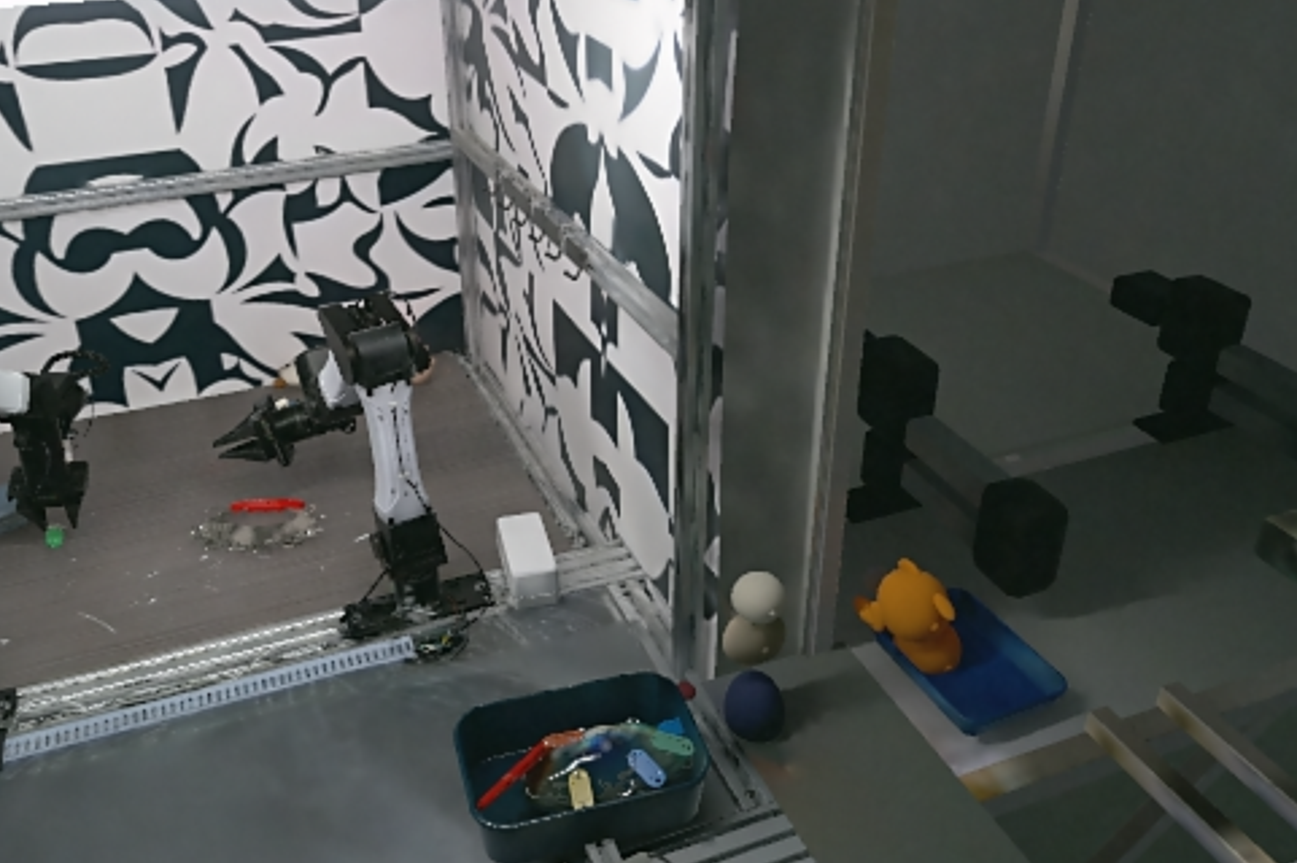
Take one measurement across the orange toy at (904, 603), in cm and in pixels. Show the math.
True span ~ 15.4 cm
Edges: (865, 569), (959, 652)
Span in pixels = sqrt((959 - 865)**2 + (652 - 569)**2) = 125 px
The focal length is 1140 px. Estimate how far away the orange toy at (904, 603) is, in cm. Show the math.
Distance = focal length * true span / span in pixels = 1140 * 15.4 / 125 = 140.4 cm
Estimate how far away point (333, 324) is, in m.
1.432
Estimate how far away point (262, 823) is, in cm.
126.2
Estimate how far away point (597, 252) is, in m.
1.543
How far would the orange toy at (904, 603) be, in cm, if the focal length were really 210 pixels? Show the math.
Distance = focal length * true span / span in pixels = 210 * 15.4 / 125 = 25.9 cm
